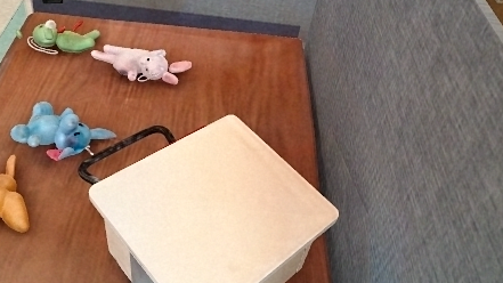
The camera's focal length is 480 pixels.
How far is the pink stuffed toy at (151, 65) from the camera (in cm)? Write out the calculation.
Physical size ≈ 10.4 cm
Edge pixels: (103, 61), (187, 68)
Size in the image = √((187 − 103)² + (68 − 61)²) = 84 px
Depth = focal length × physical size ÷ size in the image = 480 × 10.4 ÷ 84 = 59.4 cm
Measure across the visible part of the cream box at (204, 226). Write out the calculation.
Physical size ≈ 17.9 cm
Edge pixels: (122, 269), (301, 176)
Size in the image = √((301 − 122)² + (269 − 176)²) = 202 px
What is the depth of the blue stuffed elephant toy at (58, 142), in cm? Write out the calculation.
Physical size ≈ 4.9 cm
Edge pixels: (51, 158), (73, 114)
Size in the image = √((73 − 51)² + (158 − 114)²) = 49 px
Depth = focal length × physical size ÷ size in the image = 480 × 4.9 ÷ 49 = 48.0 cm
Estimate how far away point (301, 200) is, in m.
0.419
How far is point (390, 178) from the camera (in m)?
0.392
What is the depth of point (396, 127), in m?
0.390
